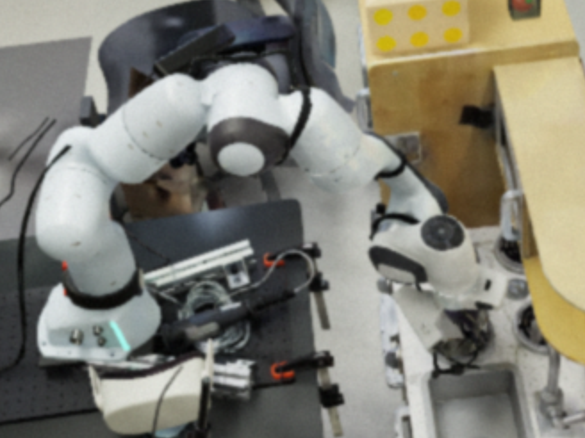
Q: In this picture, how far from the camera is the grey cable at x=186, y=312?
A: 2.33 m from the camera.
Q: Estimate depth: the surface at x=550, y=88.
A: Around 2.24 m.
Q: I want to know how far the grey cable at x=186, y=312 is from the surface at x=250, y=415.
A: I'd say 0.26 m.
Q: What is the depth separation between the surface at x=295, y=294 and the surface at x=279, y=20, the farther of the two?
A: About 0.57 m further away.
